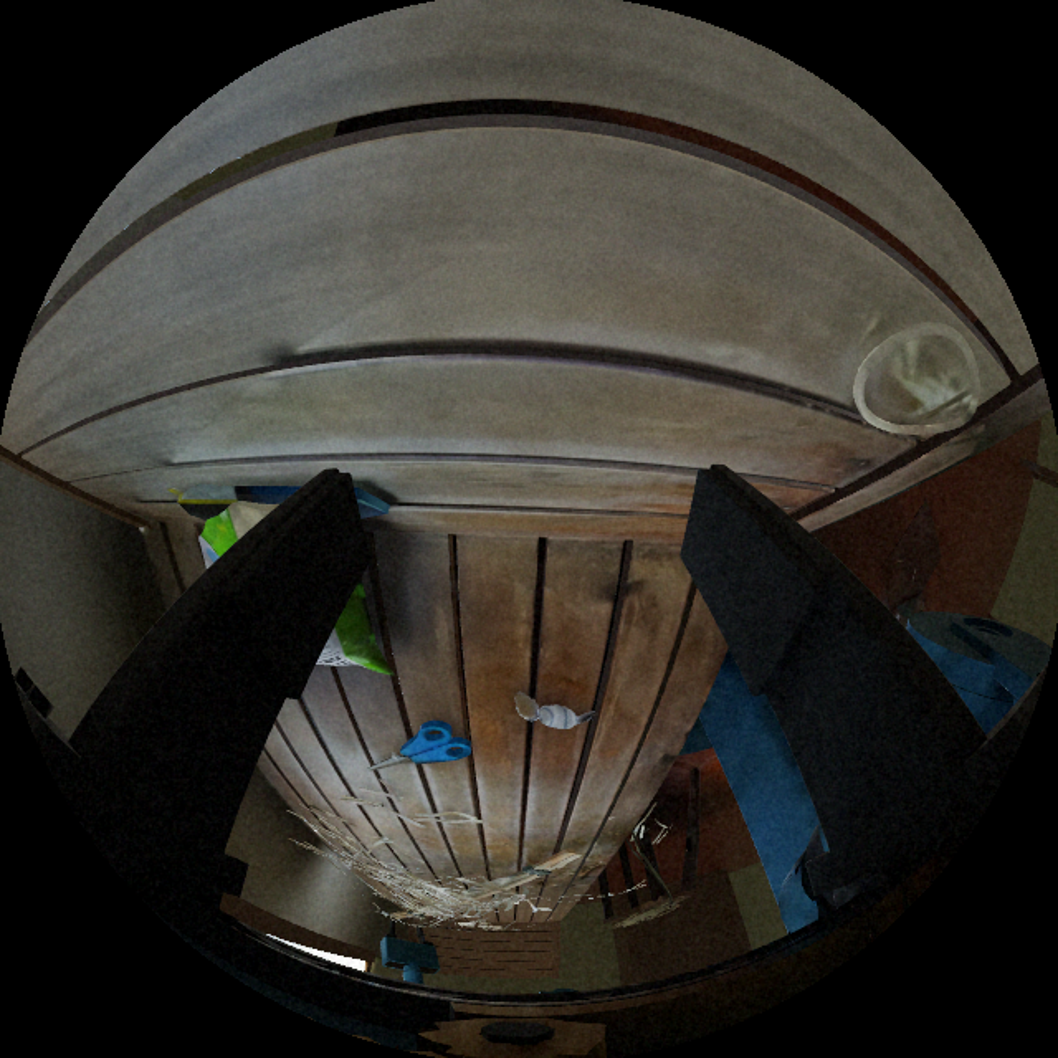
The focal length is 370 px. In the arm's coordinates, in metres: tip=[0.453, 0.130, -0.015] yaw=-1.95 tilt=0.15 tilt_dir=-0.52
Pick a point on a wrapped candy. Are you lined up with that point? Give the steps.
Wrapped candy: pixel (546, 716)
Going straight down, the gripper lands at: (521, 457)
Offset right in the picture ≈ 0.018 m
Offset up in the picture ≈ -0.235 m
Picture right, in the arm's axes = (cos(yaw), sin(yaw)) = (cos(-1.95), sin(-1.95)) = (-0.370, -0.929)
Picture up, in the arm's axes = (-sin(yaw), cos(yaw)) = (0.929, -0.370)
Move = offset right · picture right + offset up · picture up = 0.018 · (-0.370, -0.929) + (-0.235) · (0.929, -0.370) = (-0.225, 0.070) m
New position = tip + move = (0.453, 0.130) + (-0.225, 0.070) = (0.228, 0.200) m
Length of the move = √((-0.225)² + 0.070²) = 0.236 m
Lined up (within 0.02 m)? 0.236 ≥ 0.02, so no
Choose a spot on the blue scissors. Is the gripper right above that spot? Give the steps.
Blue scissors: pixel (424, 744)
Going straight down, the gripper lands at: (521, 457)
Offset right in the picture ≈ -0.104 m
Offset up in the picture ≈ -0.295 m
Picture right, in the arm's axes = (cos(yaw), sin(yaw)) = (cos(-1.95), sin(-1.95)) = (-0.370, -0.929)
Picture up, in the arm's axes = (-sin(yaw), cos(yaw)) = (0.929, -0.370)
Move = offset right · picture right + offset up · picture up = -0.104 · (-0.370, -0.929) + (-0.295) · (0.929, -0.370) = (-0.236, 0.206) m
New position = tip + move = (0.453, 0.130) + (-0.236, 0.206) = (0.217, 0.336) m
Length of the move = √((-0.236)² + 0.206²) = 0.313 m
Lined up (within 0.02 m)? 0.313 ≥ 0.02, so no
